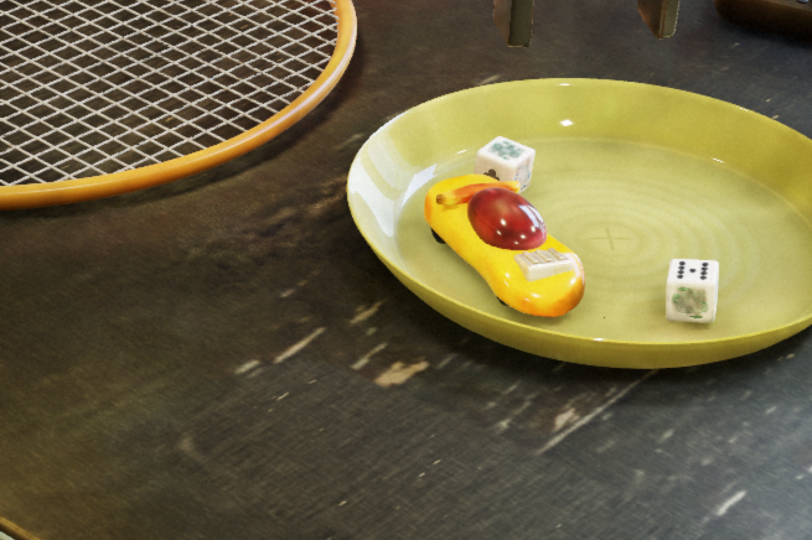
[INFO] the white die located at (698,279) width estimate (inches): 0.7
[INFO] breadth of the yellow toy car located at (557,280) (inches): 1.1
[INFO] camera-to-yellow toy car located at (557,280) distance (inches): 32.1
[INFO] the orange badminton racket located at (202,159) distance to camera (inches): 34.6
